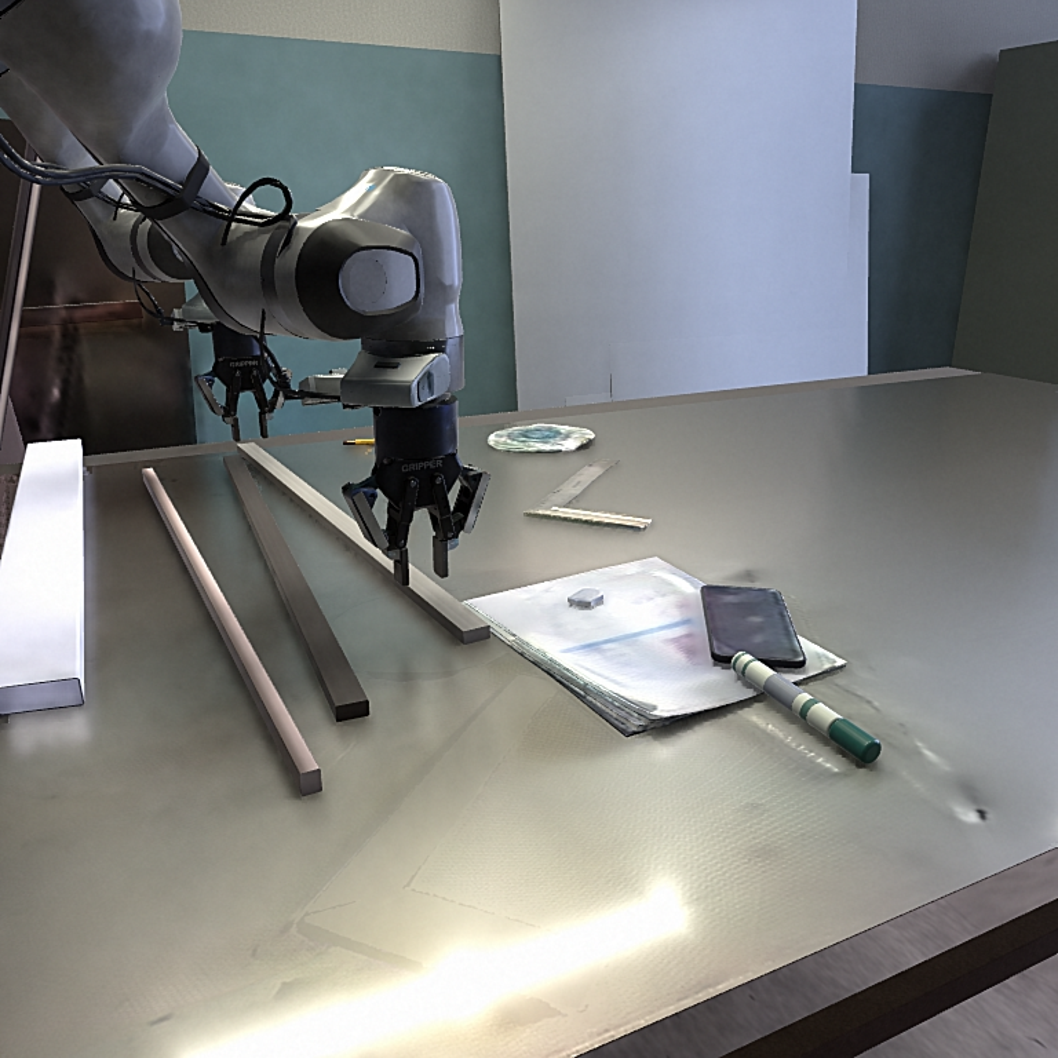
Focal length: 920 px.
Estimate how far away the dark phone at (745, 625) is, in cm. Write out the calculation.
True size ~ 7.9 cm
Opposite edges: (705, 622), (794, 629)
Size in pixels = sqrt((794 - 705)**2 + (629 - 622)**2) = 89 px
Distance = focal length * true size / size in pixels = 920 * 7.9 / 89 = 81.7 cm
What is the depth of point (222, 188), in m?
0.714
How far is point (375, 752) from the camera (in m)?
0.657
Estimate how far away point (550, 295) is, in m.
2.536
